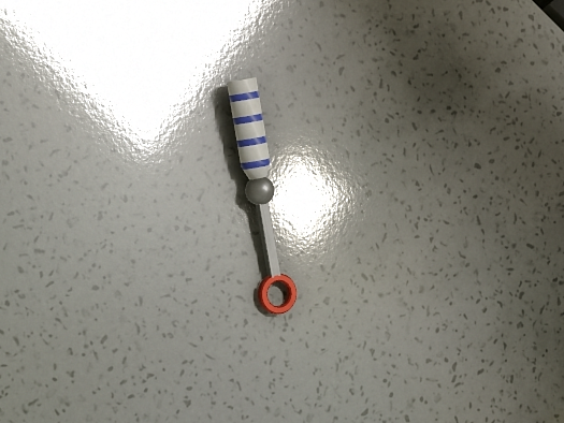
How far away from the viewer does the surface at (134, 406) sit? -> 73.9 centimetres
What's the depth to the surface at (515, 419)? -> 82.2 centimetres
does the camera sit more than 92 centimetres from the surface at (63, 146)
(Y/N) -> N
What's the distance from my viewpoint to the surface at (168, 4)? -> 76.1 centimetres
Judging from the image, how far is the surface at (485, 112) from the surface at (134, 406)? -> 22.4 centimetres
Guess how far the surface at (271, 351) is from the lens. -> 76.9 centimetres
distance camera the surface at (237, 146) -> 76.3 centimetres
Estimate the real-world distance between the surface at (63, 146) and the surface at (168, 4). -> 8.0 centimetres
